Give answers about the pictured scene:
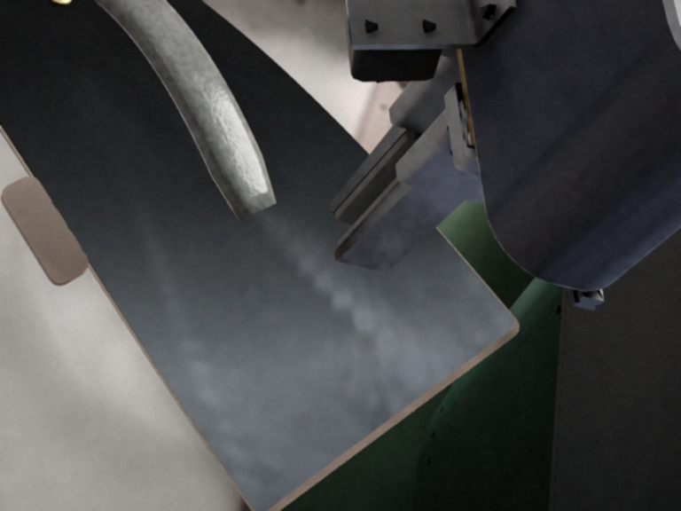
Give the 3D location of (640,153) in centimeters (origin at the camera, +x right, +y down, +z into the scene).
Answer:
(7.2, -2.4, 41.9)

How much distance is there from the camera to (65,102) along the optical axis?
2.016 feet

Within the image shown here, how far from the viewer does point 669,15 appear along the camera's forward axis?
0.406 m

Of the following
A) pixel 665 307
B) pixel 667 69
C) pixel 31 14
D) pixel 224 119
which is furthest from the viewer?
pixel 665 307

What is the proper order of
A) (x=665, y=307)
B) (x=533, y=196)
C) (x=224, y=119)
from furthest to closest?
(x=665, y=307) > (x=224, y=119) > (x=533, y=196)

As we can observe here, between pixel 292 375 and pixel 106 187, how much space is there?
0.091 meters

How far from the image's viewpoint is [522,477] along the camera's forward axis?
109.2 cm

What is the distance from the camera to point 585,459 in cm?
105.5

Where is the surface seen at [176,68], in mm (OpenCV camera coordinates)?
(-55, -63, 590)

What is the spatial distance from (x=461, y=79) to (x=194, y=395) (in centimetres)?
16.0

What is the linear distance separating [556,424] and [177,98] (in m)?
0.533

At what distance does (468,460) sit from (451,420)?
2.85 inches

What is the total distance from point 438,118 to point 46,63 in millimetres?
174

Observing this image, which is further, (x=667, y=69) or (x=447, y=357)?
(x=447, y=357)

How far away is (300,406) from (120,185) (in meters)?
0.099

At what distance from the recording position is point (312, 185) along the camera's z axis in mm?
629

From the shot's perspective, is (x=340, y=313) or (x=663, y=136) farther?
(x=340, y=313)

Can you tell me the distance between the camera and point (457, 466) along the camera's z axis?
48.76 inches

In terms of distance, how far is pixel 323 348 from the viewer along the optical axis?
605mm

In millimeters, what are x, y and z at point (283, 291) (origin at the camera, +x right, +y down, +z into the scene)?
(-20, 13, 610)

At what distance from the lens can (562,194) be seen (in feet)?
1.438

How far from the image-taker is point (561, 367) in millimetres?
1083

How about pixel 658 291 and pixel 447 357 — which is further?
pixel 658 291
